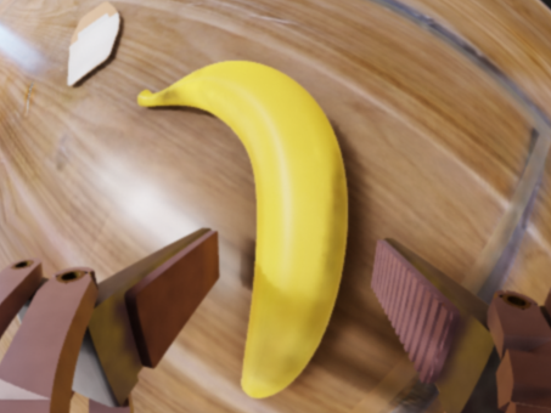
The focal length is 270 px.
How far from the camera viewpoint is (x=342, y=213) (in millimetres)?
92

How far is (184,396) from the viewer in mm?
113

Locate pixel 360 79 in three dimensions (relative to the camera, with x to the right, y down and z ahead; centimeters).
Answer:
(4.5, -7.2, 13.4)

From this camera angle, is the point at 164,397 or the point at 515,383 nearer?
the point at 515,383

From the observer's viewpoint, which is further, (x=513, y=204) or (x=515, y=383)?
(x=513, y=204)

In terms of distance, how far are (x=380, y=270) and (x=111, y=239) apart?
13.5 cm

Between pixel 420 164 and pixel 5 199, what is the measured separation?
303 mm

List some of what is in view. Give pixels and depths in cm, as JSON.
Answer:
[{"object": "yellow banana", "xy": [311, 168], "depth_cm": 9.0}]

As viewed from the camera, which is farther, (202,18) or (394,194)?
(202,18)

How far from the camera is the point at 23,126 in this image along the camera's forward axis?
6.16 inches

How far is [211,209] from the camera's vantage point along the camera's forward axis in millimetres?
128

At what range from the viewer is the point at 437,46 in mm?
136

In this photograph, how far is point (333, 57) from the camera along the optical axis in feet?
0.452

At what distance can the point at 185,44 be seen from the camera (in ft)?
0.487

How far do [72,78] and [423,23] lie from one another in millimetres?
257

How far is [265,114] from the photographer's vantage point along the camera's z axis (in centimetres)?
9.5

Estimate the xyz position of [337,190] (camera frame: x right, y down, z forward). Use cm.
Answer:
(2.1, -0.6, 9.2)

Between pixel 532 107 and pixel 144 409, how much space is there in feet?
1.084
